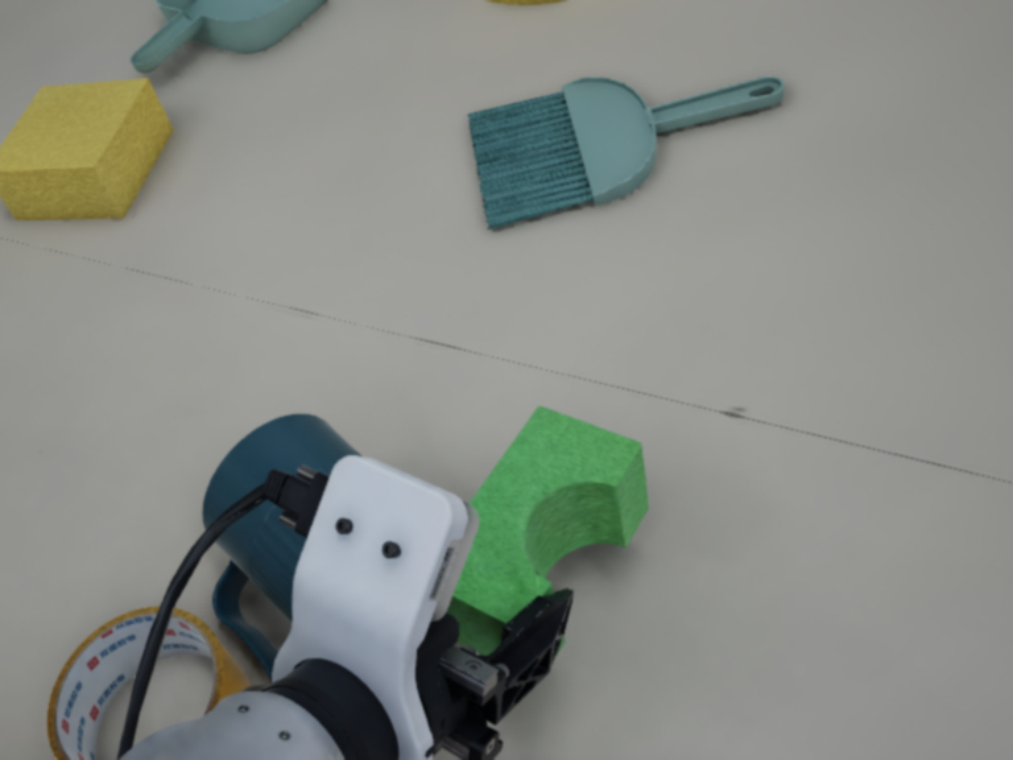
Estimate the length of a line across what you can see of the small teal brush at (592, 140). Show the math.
Real span ≈ 19.1 cm
Edges: (477, 166), (783, 98)
Span in the image = sqrt((783 - 477)^2 + (166 - 98)^2) = 313 px
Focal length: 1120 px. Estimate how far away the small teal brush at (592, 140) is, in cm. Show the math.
Distance from the camera = focal length * real span / span in the image = 1120 * 19.1 / 313 = 68.3 cm
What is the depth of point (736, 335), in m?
0.59
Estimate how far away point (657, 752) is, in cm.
46.5
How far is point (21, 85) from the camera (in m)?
0.99
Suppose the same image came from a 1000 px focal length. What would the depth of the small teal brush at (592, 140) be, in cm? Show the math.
Distance from the camera = focal length * real span / span in the image = 1000 * 19.1 / 313 = 61.0 cm
